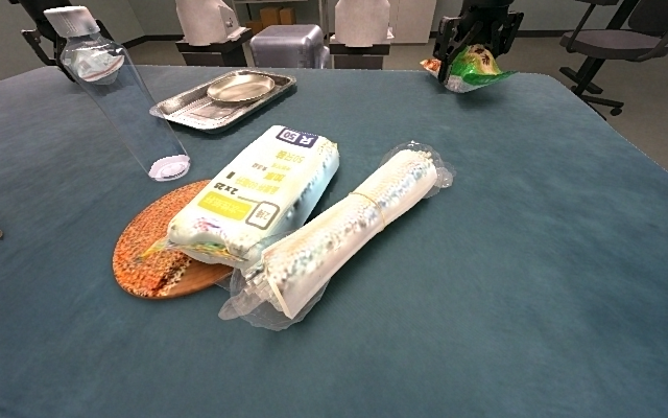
The camera's distance to the spot at pixel <84, 250> comes out to 25 cm.
From the lens, the clear water bottle @ <146, 131> is about 27 cm away.
The silver metal tray @ <184, 107> appears at a camera distance of 47 cm.
